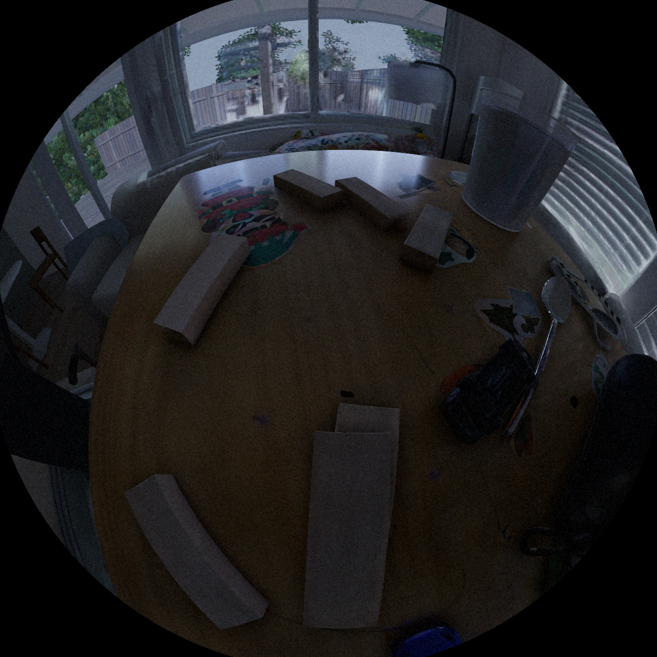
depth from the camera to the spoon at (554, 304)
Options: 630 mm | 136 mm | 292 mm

136 mm

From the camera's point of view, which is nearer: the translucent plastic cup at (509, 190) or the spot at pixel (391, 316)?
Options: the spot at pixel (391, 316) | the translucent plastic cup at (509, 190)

the spot at pixel (391, 316)

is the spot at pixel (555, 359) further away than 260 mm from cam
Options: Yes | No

No

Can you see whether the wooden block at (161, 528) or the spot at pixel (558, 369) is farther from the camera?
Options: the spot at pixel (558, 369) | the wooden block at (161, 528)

the spot at pixel (558, 369)

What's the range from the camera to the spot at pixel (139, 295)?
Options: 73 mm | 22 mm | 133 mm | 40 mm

133 mm

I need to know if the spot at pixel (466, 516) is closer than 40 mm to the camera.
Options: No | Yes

No

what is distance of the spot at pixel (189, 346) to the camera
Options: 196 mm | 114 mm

114 mm

